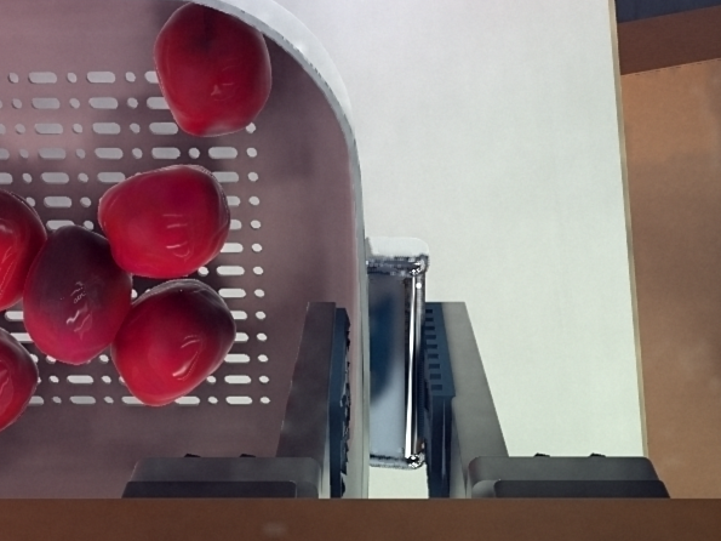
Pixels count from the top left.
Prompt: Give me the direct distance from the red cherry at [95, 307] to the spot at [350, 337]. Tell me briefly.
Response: Roughly 6.4 centimeters in a straight line.

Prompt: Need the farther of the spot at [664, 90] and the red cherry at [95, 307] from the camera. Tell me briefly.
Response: The spot at [664, 90], it's more distant.

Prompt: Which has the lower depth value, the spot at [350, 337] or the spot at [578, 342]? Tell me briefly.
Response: I'd say the spot at [350, 337].

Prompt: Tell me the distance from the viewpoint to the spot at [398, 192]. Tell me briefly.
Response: I'd say 32.5 centimeters.

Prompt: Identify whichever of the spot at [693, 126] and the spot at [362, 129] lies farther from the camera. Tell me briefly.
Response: The spot at [693, 126].

